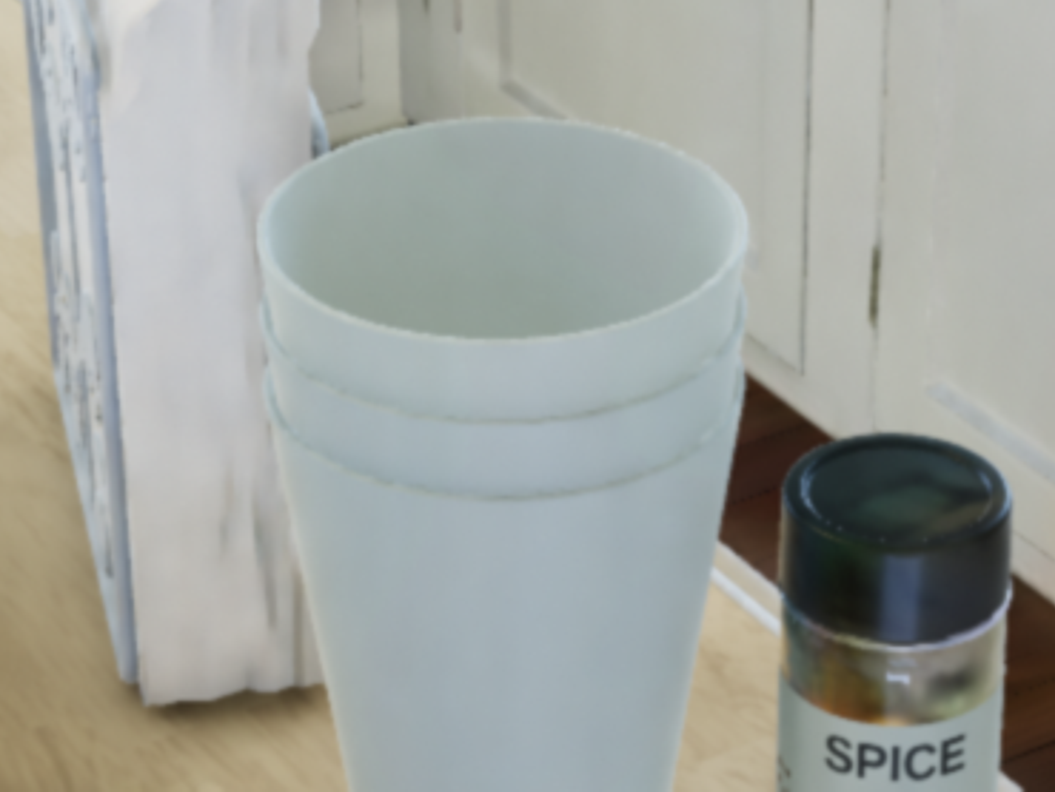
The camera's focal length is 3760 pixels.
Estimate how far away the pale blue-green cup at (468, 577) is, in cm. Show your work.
Actual span ≈ 7.5 cm
Endpoints: (305, 581), (709, 573)
Span in pixels = √((709 - 305)² + (581 - 573)²) = 404 px
Depth = focal length × actual span / span in pixels = 3760 × 7.5 / 404 = 69.8 cm
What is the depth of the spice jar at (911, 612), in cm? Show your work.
Actual span ≈ 4.3 cm
Endpoints: (781, 611), (1006, 614)
Span in pixels = √((1006 - 781)² + (614 - 611)²) = 225 px
Depth = focal length × actual span / span in pixels = 3760 × 4.3 / 225 = 71.9 cm
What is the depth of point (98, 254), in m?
0.781
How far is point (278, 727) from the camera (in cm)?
82.4
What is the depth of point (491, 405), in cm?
65.9
